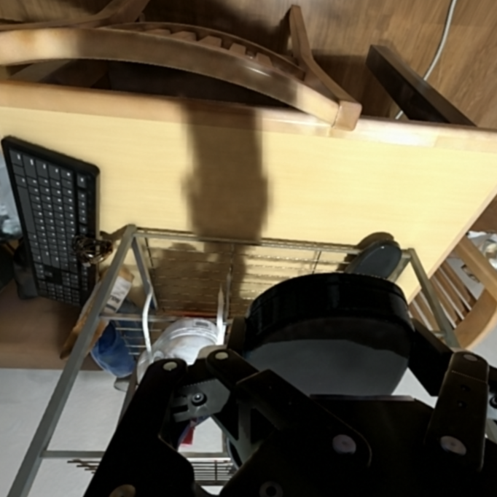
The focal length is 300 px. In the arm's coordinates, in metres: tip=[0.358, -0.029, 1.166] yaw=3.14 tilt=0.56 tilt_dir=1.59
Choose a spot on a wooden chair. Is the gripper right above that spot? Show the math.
Wooden chair: at (268, 80)
Where the gripper would land: (272, 1)
Error right in the picture ≈ -0.026 m
Error up in the picture ≈ 0.037 m (as if seen from straight overhead; perspective puts the point's pixel below the landing spot)
Picture right, in the arm's axes = (cos(yaw), sin(yaw)) = (cos(3.14), sin(3.14)) = (-1.000, 0.002)
Picture up, in the arm's axes = (-sin(yaw), cos(yaw)) = (-0.002, -1.000)
Move = error right · picture right + error up · picture up = -0.026 · (-1.000, 0.002) + 0.037 · (-0.002, -1.000) = (0.026, -0.037) m
Target = tip + move = (0.358, -0.029) + (0.026, -0.037) = (0.384, -0.066) m
Length of the move = √(0.026² + (-0.037)²) = 0.045 m
Lined up (within 0.02 m)? 0.045 ≥ 0.02, so no
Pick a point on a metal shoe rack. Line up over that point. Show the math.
Metal shoe rack: at (17, 496)
Where the gripper would land: (272, 1)
Error right in the picture ≈ -0.295 m
Error up in the picture ≈ -0.252 m
Picture right, in the arm's axes = (cos(yaw), sin(yaw)) = (cos(3.14), sin(3.14)) = (-1.000, 0.002)
Picture up, in the arm's axes = (-sin(yaw), cos(yaw)) = (-0.002, -1.000)
Move = error right · picture right + error up · picture up = -0.295 · (-1.000, 0.002) + (-0.252) · (-0.002, -1.000) = (0.296, 0.251) m
Target = tip + move = (0.358, -0.029) + (0.296, 0.251) = (0.654, 0.222) m
Length of the move = √(0.296² + 0.251²) = 0.388 m
Lined up already (within 0.02 m)? 0.388 ≥ 0.02, so no
